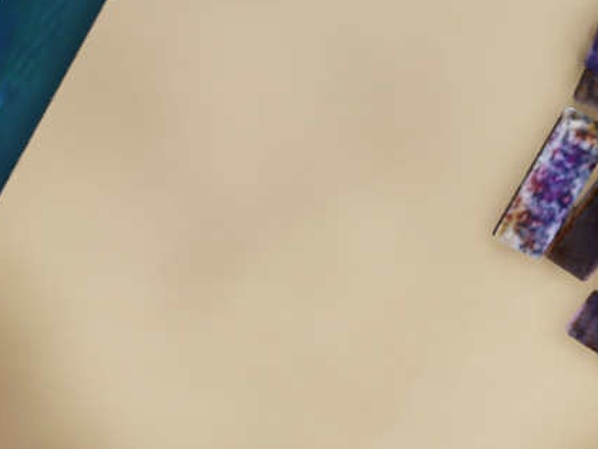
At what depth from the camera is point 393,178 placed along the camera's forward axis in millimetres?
222

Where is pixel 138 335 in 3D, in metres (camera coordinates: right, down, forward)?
(-0.032, 0.022, 0.230)

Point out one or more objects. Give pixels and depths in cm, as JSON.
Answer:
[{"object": "flat rectangular block", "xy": [537, 193], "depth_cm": 22.1}]

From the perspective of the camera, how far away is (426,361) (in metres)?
0.232

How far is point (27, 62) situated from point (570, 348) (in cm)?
11.9

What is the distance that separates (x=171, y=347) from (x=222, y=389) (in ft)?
0.045

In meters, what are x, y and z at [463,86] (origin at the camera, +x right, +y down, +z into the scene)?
(0.030, -0.025, 0.217)

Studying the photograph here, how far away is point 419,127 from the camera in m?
0.219

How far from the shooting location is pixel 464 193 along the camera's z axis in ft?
0.732

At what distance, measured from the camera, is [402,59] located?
216 millimetres

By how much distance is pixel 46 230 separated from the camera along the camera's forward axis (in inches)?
8.79

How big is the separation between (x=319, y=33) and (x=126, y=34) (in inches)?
1.38

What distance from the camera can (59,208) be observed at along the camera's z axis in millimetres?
222

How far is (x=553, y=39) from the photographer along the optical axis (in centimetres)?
21.5
